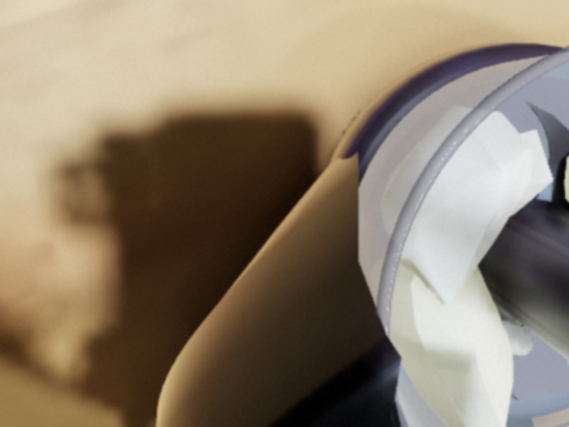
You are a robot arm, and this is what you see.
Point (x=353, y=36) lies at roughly 21.6 centimetres from the camera.
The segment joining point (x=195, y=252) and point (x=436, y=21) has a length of 9.6 centimetres.
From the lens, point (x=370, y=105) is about 20.7 centimetres away.
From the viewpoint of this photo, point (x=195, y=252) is 22.3 centimetres away.
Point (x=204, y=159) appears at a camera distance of 21.9 centimetres.
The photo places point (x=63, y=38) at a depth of 21.2 centimetres.
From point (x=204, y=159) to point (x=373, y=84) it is 5.3 centimetres.
